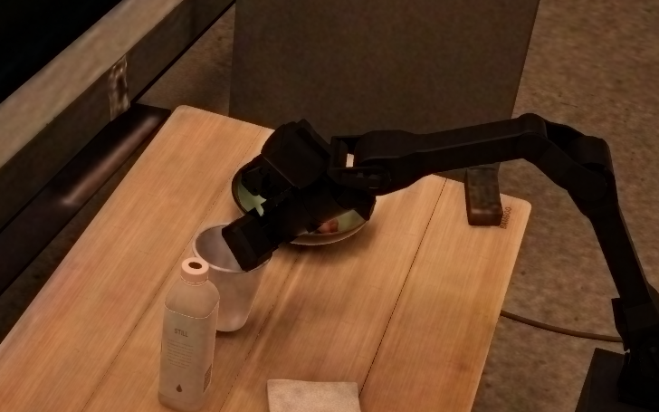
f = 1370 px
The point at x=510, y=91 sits 2.4 m from the camera.
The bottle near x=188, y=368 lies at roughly 1.6 m from the camera.
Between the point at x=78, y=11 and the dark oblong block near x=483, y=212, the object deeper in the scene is the point at x=78, y=11.
